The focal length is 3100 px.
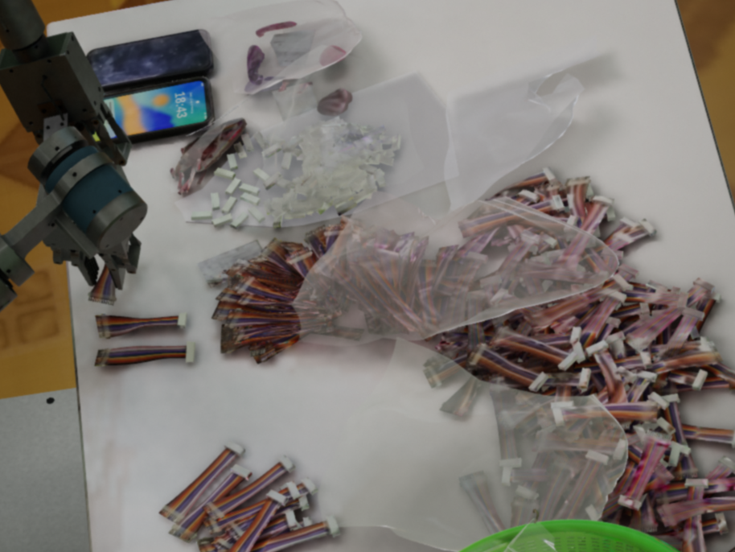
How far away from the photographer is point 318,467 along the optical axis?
9.990 ft

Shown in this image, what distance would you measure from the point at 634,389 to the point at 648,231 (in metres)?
0.229

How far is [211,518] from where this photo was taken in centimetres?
301.0

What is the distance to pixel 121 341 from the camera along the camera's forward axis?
10.467 feet

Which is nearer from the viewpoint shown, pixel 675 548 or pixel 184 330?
pixel 675 548

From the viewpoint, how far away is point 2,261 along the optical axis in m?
2.773

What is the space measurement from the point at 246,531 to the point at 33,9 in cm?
56.4

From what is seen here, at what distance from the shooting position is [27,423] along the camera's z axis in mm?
3723

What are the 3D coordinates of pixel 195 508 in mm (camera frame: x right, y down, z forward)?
(-168, 227, 3027)

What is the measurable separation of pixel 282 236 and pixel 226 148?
14.5 centimetres

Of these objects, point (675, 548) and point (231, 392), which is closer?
point (675, 548)

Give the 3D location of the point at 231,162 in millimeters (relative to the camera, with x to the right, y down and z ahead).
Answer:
(-146, -122, 3334)

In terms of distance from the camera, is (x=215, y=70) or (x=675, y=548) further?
(x=215, y=70)

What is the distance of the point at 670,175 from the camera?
3.242 meters

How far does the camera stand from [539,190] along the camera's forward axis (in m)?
3.240

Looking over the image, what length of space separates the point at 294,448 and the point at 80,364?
261 mm

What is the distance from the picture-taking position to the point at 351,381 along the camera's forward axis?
3113 mm
